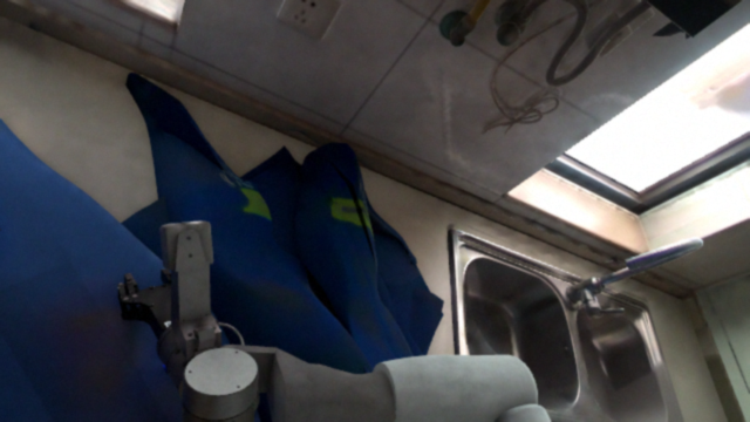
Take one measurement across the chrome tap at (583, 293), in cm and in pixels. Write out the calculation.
Real span ≈ 9.9 cm
Endpoints: (569, 299), (604, 286)
Span in pixels = √((604 − 569)² + (299 − 286)²) = 37 px
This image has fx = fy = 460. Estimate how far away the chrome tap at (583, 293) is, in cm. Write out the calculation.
Distance = focal length × real span / span in pixels = 460 × 9.9 / 37 = 123.1 cm
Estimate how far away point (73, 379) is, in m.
0.55
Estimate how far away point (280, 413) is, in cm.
44.3
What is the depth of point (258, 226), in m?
0.79
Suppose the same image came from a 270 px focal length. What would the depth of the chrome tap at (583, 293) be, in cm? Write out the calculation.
Distance = focal length × real span / span in pixels = 270 × 9.9 / 37 = 72.2 cm
